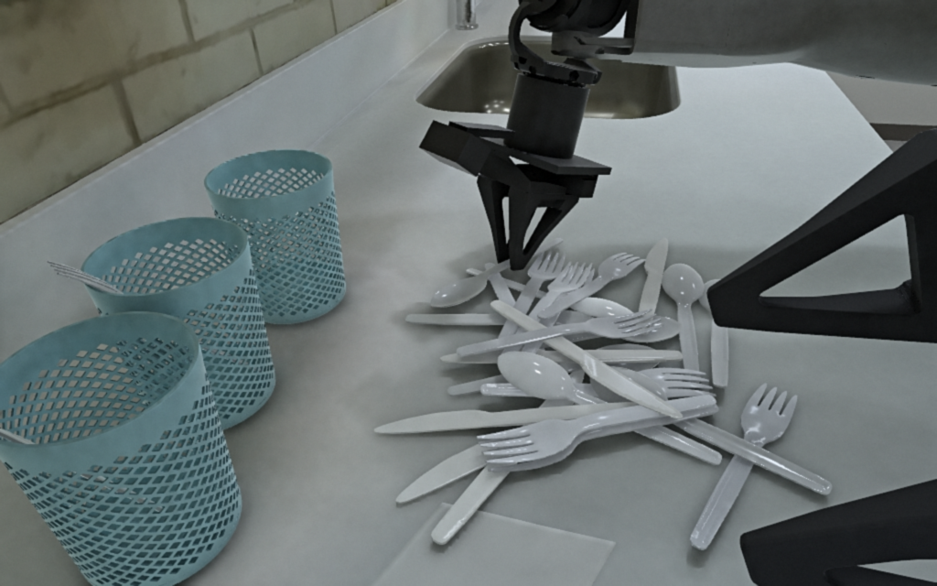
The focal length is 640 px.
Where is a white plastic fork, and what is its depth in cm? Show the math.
Position in the image: (559, 432)
Edges: (483, 453), (657, 412)
Size in the image = sqrt((657 - 483)**2 + (453 - 412)**2) = 179 px
Actual size ~ 11.0 cm
Depth = focal length * actual size / size in the image = 640 * 11.0 / 179 = 39.3 cm
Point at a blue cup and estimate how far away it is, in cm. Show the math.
Position in the image: (243, 397)
Edges: (128, 231), (274, 368)
Size in the image = sqrt((274 - 128)**2 + (368 - 231)**2) = 200 px
Actual size ~ 12.5 cm
Depth = focal length * actual size / size in the image = 640 * 12.5 / 200 = 40.0 cm
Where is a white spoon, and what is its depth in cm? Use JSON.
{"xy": [720, 379], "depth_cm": 41.5}
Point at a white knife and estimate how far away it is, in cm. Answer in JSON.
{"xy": [650, 290], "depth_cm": 50.9}
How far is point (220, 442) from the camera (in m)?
0.32
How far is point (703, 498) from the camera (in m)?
0.35
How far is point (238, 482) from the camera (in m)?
0.37
